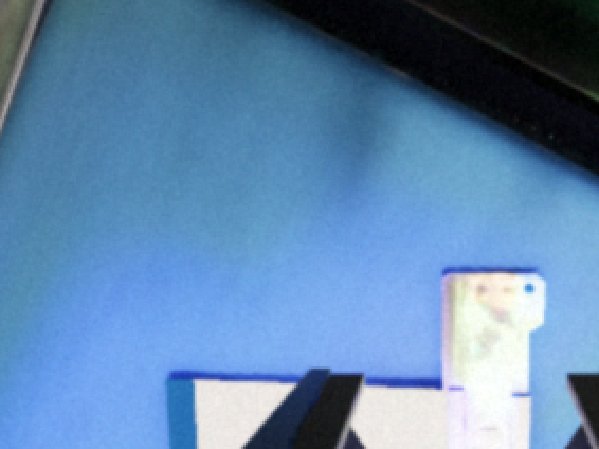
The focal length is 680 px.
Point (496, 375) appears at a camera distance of 21.3 centimeters.
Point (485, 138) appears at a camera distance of 20.8 centimeters.
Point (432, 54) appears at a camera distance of 25.0 centimeters.
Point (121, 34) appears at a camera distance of 22.8 centimeters.
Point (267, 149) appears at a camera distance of 22.3 centimeters.
